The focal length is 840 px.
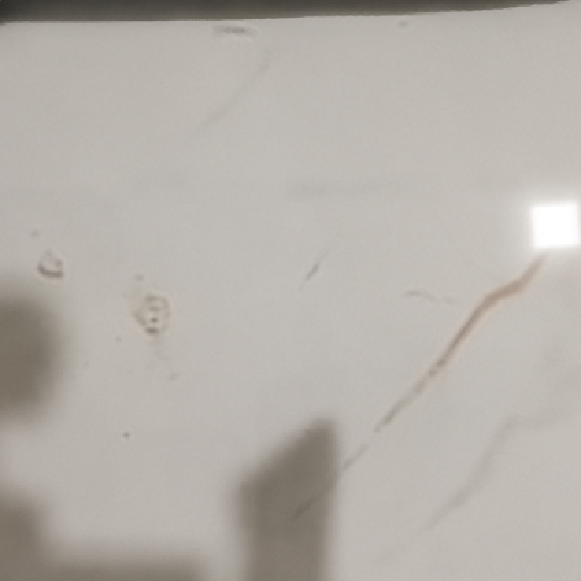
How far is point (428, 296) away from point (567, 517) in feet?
0.243

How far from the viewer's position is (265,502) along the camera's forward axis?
9.38 inches

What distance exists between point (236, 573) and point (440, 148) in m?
0.132

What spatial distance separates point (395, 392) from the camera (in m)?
0.236

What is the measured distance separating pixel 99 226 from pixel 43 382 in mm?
46

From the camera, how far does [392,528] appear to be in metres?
0.237

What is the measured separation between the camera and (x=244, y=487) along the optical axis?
238 millimetres

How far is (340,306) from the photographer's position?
236 mm

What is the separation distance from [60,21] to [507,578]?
7.91 inches

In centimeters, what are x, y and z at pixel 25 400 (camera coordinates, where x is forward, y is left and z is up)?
(24.0, 7.3, -3.1)

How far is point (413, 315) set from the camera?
0.774 feet

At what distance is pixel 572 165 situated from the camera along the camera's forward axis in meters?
0.234

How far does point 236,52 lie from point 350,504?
0.131 metres

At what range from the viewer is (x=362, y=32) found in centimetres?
23.5

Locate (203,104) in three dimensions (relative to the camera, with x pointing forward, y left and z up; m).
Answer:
(0.237, 0.024, 0.052)

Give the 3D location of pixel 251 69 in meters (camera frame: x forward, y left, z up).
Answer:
(0.236, 0.011, 0.062)

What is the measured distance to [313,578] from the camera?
9.38 inches
